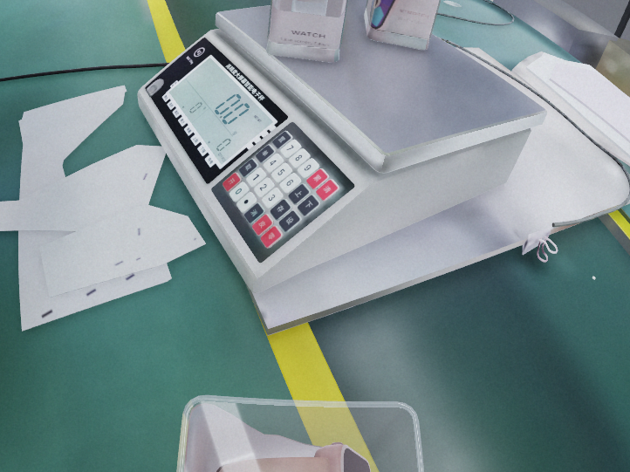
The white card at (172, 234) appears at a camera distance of 36 centimeters.
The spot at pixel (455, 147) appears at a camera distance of 33 centimeters.
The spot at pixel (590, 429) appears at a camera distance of 30 centimeters.
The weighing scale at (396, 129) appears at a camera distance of 32 centimeters.
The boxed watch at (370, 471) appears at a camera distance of 14 centimeters.
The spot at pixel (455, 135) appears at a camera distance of 33 centimeters.
